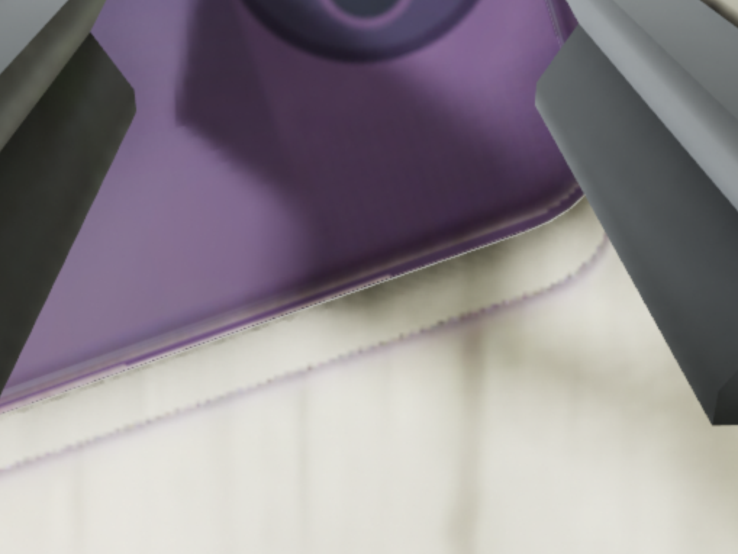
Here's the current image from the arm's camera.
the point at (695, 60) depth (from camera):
78 mm
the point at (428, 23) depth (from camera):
153 mm
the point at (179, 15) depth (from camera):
152 mm
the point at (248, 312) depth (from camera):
158 mm
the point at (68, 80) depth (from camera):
111 mm
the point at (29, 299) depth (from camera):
82 mm
